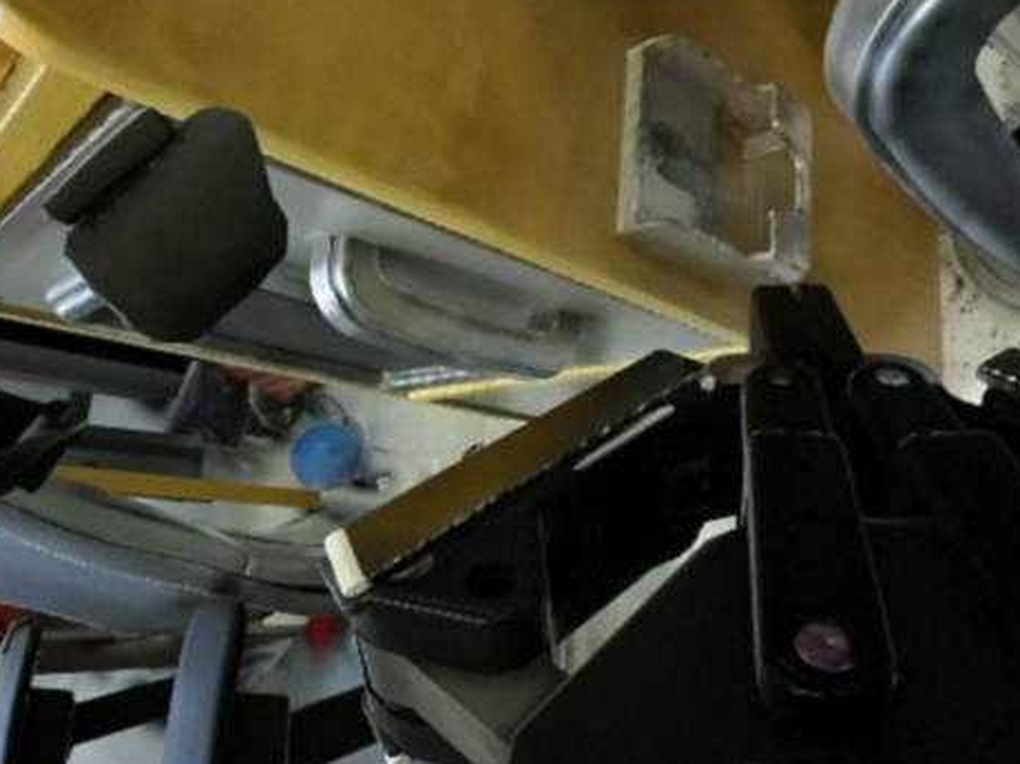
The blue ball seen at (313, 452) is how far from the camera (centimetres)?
Depth: 184 cm.
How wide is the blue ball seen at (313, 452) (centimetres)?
16 cm or so.
